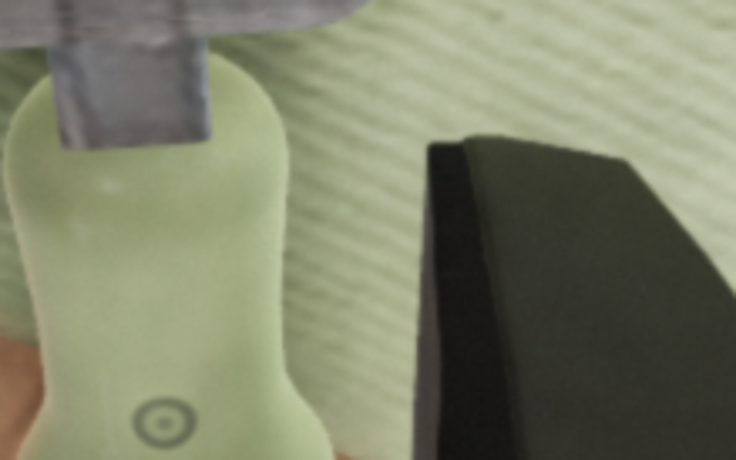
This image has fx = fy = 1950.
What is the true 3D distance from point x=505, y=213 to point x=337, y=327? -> The segment joining point x=505, y=213 and point x=337, y=327 has a length of 4.5 cm.
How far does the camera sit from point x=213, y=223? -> The distance between the camera and point x=213, y=223 comes out to 11.7 cm.
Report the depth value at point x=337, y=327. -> The picture puts point x=337, y=327 at a depth of 14.4 cm.
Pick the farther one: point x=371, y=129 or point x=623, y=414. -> As for point x=371, y=129 and point x=623, y=414, the farther away is point x=371, y=129.
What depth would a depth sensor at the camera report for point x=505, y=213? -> The distance between the camera and point x=505, y=213 comes out to 10.1 cm.
